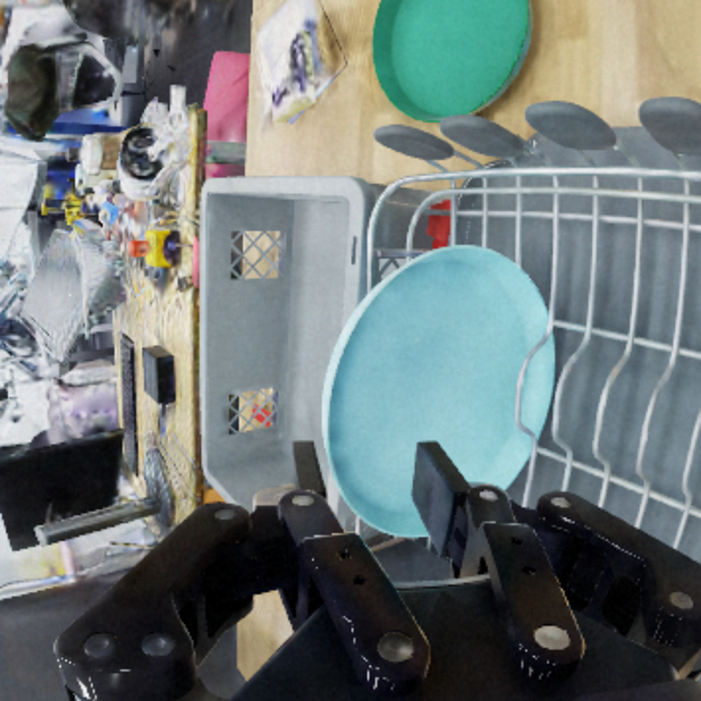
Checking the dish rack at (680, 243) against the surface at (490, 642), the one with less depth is the surface at (490, 642).
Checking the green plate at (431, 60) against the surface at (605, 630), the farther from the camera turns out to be the green plate at (431, 60).
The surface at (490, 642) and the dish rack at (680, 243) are 30.5 centimeters apart.
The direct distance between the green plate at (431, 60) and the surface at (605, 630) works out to 49.2 centimeters.
